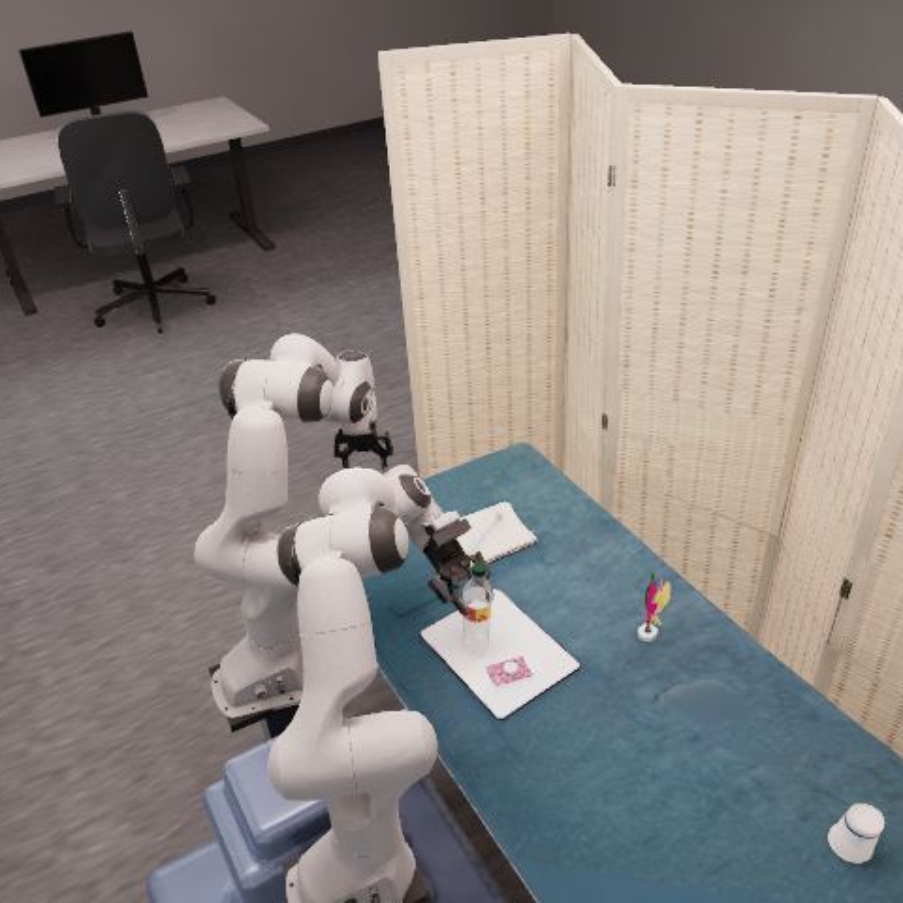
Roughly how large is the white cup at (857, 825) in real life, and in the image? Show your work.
Physical span ≈ 10.5 cm
Edges: (844, 859), (866, 803)
Apparent span = √((866 − 844)² + (859 − 803)²) = 60 px
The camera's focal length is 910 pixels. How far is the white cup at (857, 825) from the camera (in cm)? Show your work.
Distance from the camera = focal length × physical span / apparent span = 910 × 10.5 / 60 = 159.2 cm
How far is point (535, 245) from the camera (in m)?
2.697
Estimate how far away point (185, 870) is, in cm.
212.5
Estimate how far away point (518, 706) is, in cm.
186.3
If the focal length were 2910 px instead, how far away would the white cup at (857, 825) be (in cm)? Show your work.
Distance from the camera = focal length × physical span / apparent span = 2910 × 10.5 / 60 = 509.2 cm
